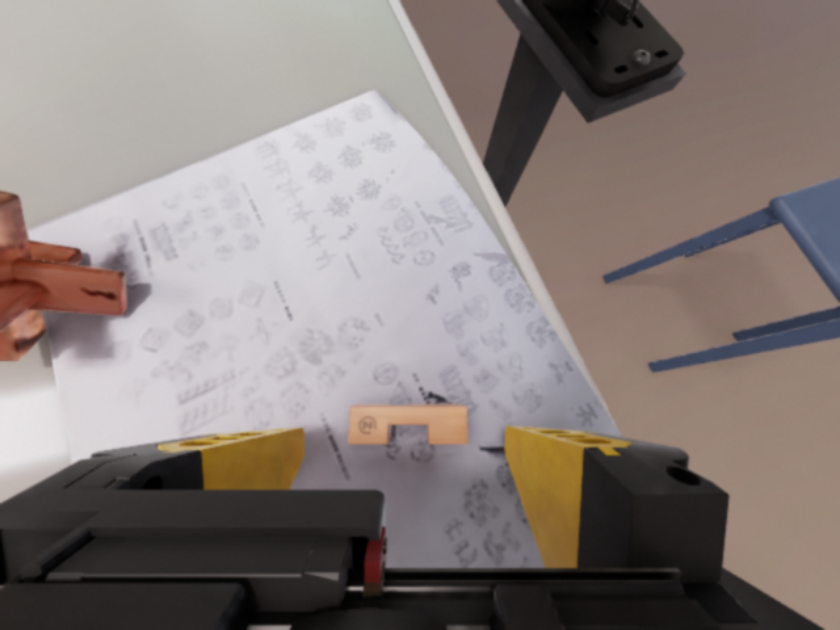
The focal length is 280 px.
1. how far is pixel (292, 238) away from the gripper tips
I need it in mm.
The distance from the fingertips to pixel (292, 238) is 149 millimeters.
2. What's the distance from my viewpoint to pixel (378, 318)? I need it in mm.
The depth of pixel (378, 318) is 176 millimeters.
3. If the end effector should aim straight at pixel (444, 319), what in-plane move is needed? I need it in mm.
To aim the arm at pixel (444, 319), jog it 22 millimeters right and 54 millimeters up.
